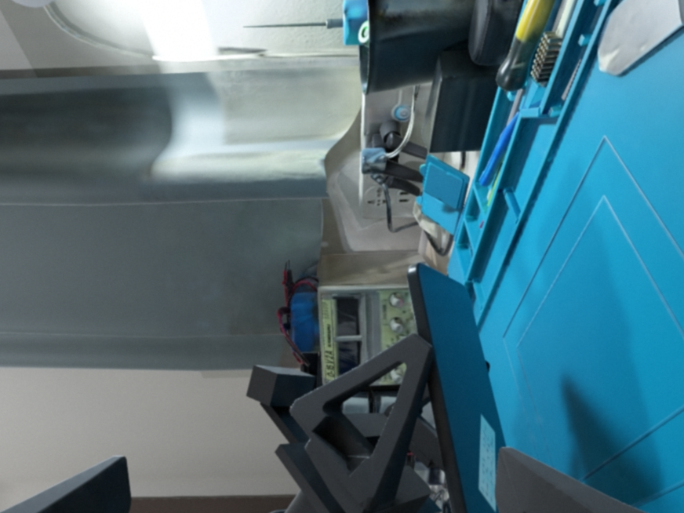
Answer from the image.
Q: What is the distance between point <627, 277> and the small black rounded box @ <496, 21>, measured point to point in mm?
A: 218 millimeters
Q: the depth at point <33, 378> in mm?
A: 1141 millimeters
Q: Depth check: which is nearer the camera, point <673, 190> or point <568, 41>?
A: Point <673, 190>
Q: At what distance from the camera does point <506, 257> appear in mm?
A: 368 millimeters
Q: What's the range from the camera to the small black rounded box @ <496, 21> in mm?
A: 342 millimeters
